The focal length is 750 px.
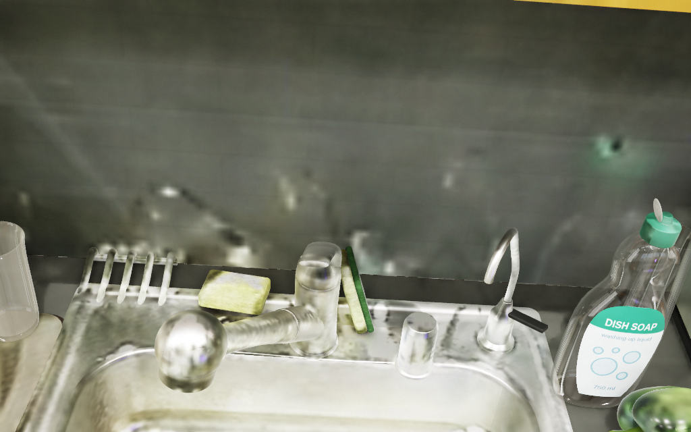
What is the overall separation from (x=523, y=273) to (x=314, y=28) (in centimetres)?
41.3

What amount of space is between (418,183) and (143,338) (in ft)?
1.168

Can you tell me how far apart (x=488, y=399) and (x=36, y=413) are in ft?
1.565

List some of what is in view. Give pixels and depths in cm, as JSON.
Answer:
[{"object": "wire rack", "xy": [115, 258], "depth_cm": 93.3}, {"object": "yellow sponge", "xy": [237, 289], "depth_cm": 88.2}, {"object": "dish soap bottle", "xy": [595, 343], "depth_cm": 74.0}]

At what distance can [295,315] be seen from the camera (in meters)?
0.744

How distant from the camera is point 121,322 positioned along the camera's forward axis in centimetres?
85.5

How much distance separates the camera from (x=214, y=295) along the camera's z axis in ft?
2.859

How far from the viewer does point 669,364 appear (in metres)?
0.862

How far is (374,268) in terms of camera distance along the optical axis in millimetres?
949

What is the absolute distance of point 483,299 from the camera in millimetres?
931

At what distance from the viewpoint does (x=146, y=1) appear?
748 millimetres

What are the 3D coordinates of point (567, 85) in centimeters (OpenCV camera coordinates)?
(23.5, -13.8, 79.7)

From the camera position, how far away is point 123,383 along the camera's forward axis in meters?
0.835

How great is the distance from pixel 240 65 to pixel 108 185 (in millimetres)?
226

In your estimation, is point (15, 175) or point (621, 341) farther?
point (15, 175)

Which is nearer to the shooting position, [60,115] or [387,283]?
[60,115]

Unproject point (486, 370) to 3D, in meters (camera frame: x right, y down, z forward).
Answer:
(0.157, 0.171, 0.835)
